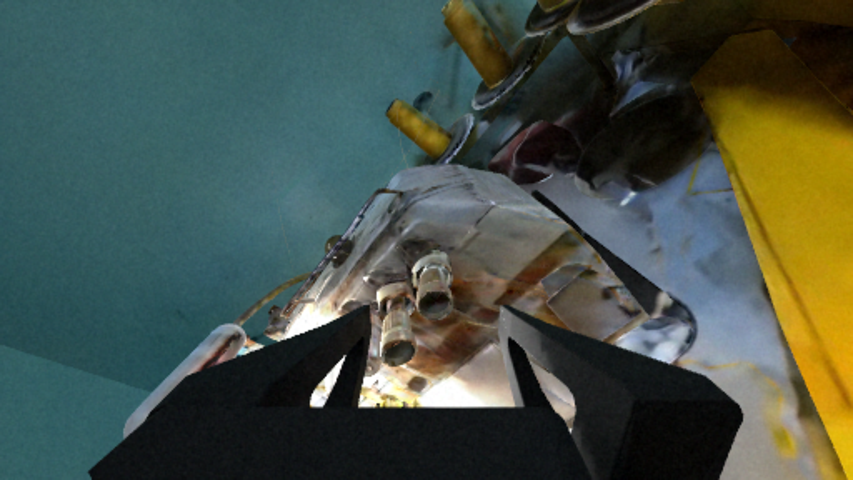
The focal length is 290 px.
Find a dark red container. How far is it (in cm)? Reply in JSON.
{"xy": [542, 154], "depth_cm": 40.1}
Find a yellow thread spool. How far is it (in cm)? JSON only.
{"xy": [407, 119], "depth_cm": 40.6}
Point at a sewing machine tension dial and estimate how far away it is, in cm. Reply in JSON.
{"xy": [433, 304], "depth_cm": 14.5}
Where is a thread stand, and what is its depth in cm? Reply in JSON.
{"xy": [590, 20], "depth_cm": 19.4}
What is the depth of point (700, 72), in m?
0.298
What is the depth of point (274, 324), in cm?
26.0
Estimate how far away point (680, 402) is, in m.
0.050
